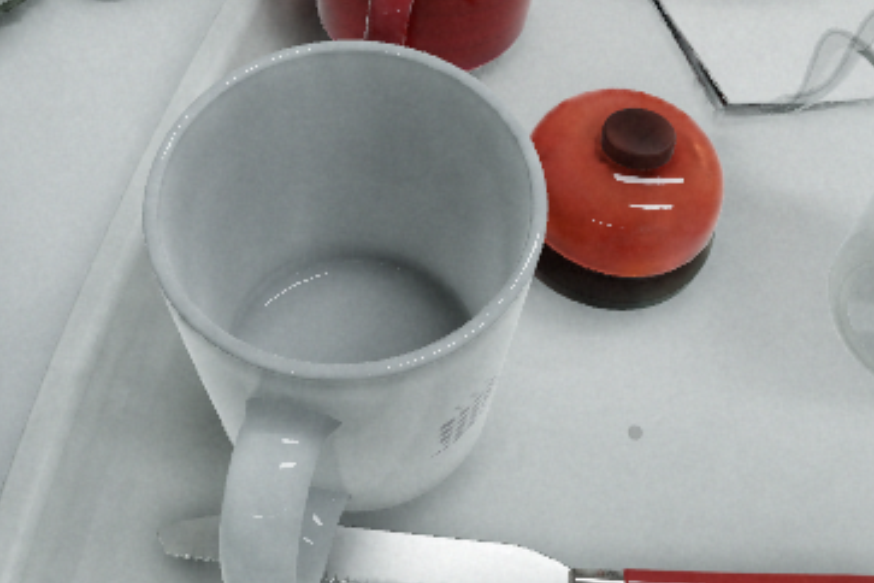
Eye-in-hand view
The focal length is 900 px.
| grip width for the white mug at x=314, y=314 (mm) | 68 |
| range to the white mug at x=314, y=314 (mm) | 258 |
